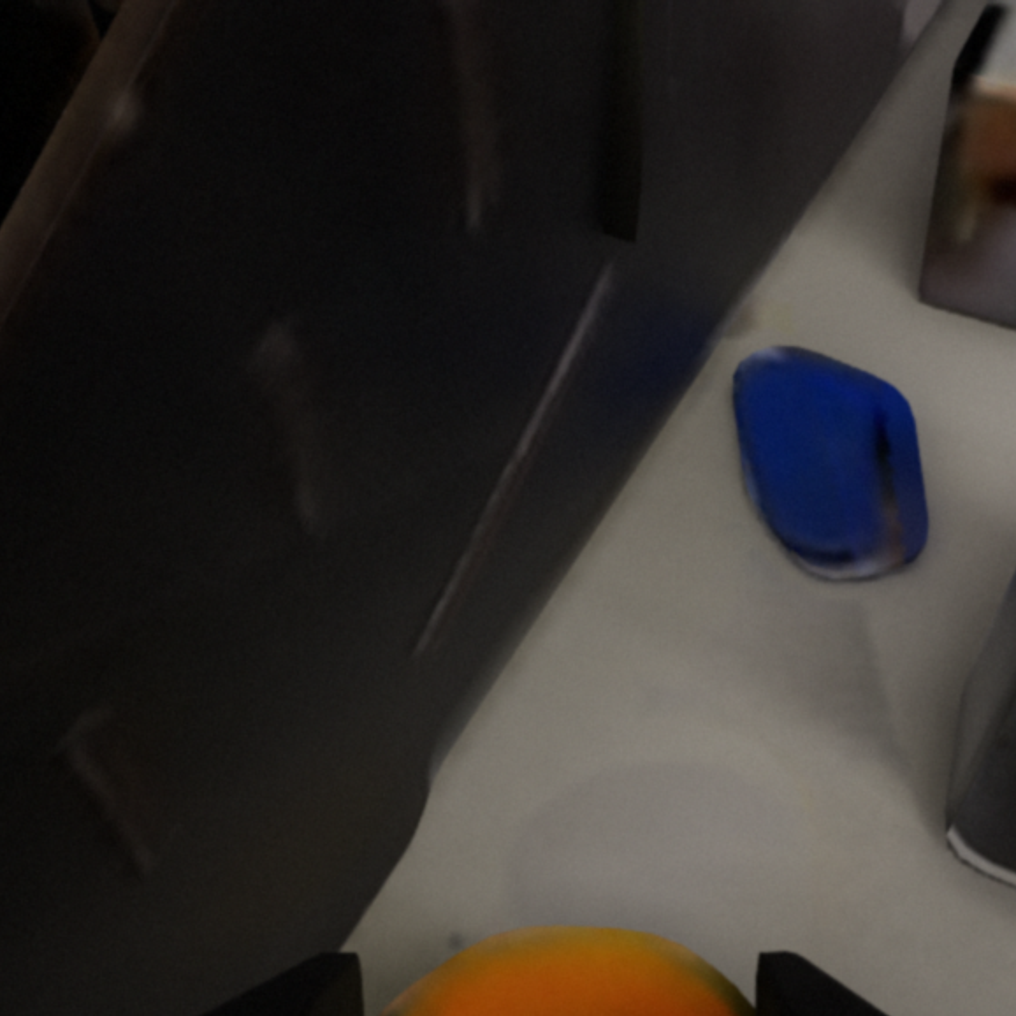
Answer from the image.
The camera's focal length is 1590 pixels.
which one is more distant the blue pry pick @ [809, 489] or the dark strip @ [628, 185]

The blue pry pick

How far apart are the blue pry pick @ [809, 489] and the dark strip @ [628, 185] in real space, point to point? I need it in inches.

2.3 inches

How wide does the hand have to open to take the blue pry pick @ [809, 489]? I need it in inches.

0.8 inches

